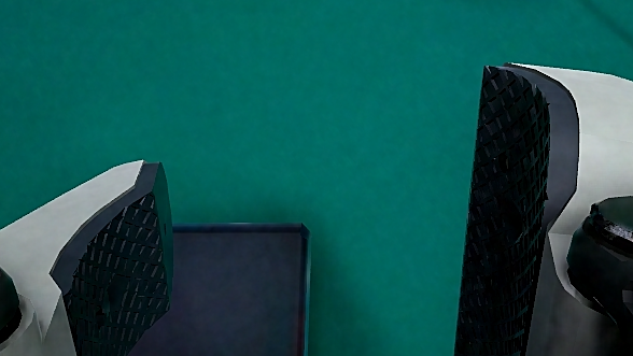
what's the forward distance to pixel [466, 187] from the fingertips along the approach axis
A) 5.9 cm
B) 25.2 cm
C) 52.3 cm
D) 12.1 cm
Answer:
A)
what's the forward distance to pixel [572, 60] from the fingertips along the approach axis
A) 17.8 cm
B) 8.7 cm
Answer:
B)
what's the forward distance to pixel [209, 302] from the fingertips along the approach axis
(in cm)
Answer:
1.7 cm
I need to center on pixel [466, 187]. Shift left or right?
A) left
B) right
Answer:
B)
If I wanted my jaws lined up with pixel [572, 60], how far would I slide sideways?
A) left 8.1 cm
B) right 8.1 cm
Answer:
B)
Which side of the fingers is pixel [209, 302] on, and how far over?
A) left 2.9 cm
B) right 2.9 cm
Answer:
A)
